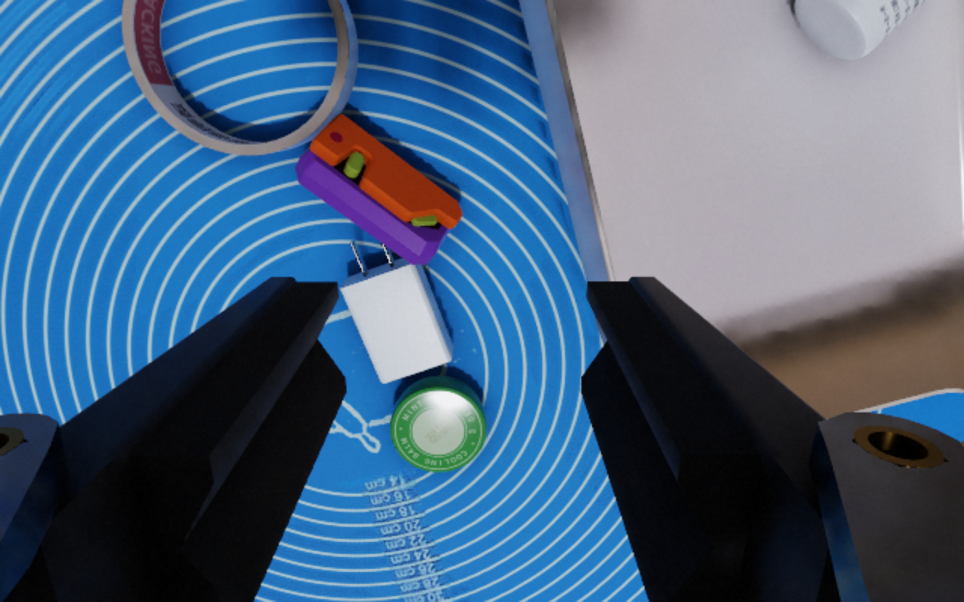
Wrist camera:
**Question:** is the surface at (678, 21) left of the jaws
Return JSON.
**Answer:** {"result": false}

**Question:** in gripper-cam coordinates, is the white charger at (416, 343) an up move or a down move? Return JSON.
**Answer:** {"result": "down"}

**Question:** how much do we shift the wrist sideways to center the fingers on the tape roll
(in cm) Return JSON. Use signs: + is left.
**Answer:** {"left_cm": 11.5}

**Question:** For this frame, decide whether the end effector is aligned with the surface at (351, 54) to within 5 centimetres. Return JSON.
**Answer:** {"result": false}

